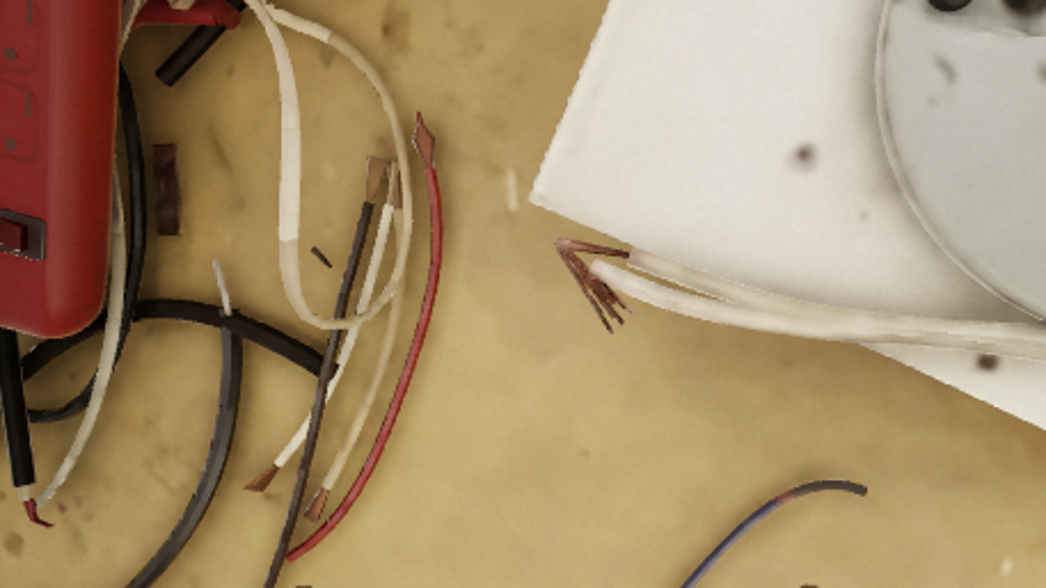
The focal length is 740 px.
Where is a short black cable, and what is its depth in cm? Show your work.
Pixel: (175, 74)
Edges: (160, 81), (216, 25)
Apparent size = √((216 - 160)² + (81 - 25)²) = 79 px
Actual size ≈ 3.4 cm
Depth = focal length · actual size / apparent size = 740 · 3.4 / 79 = 31.8 cm
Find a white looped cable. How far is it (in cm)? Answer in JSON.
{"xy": [289, 140], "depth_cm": 23.5}
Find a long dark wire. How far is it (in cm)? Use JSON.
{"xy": [330, 342], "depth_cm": 28.7}
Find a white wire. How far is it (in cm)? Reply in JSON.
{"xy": [861, 323], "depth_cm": 15.2}
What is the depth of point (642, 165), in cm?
16.3
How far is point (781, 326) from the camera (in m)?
0.155
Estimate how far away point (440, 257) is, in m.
0.289
